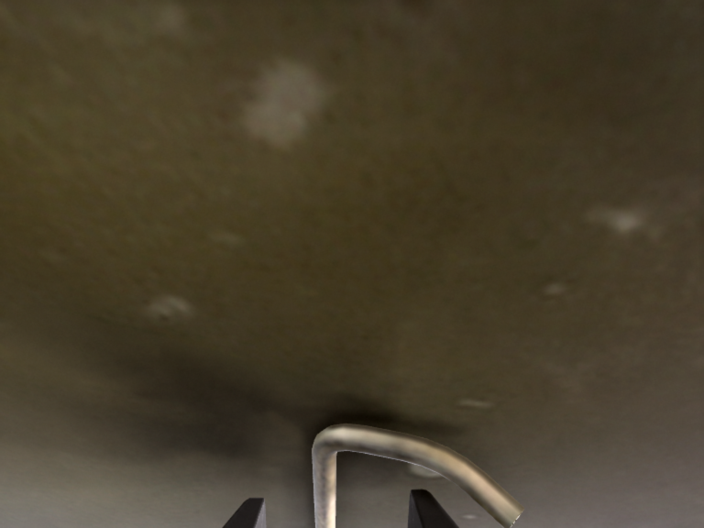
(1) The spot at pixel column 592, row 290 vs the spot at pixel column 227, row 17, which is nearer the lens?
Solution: Between the spot at pixel column 592, row 290 and the spot at pixel column 227, row 17, the lens is nearest to the spot at pixel column 227, row 17.
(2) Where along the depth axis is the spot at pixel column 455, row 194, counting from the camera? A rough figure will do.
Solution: In camera coordinates, the spot at pixel column 455, row 194 has a depth of 6 cm.
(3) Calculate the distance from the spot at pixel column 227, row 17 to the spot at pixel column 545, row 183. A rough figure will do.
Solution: The spot at pixel column 227, row 17 and the spot at pixel column 545, row 183 sit about 3 cm from each other.
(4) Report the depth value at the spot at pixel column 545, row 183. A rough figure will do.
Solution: From where the picture was taken, the spot at pixel column 545, row 183 is about 6 cm away.
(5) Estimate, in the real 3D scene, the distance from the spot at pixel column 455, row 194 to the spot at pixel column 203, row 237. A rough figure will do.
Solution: Measured point to point, the spot at pixel column 455, row 194 and the spot at pixel column 203, row 237 are 3 cm apart.
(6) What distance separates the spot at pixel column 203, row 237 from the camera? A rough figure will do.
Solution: The depth of the spot at pixel column 203, row 237 is 7 cm.
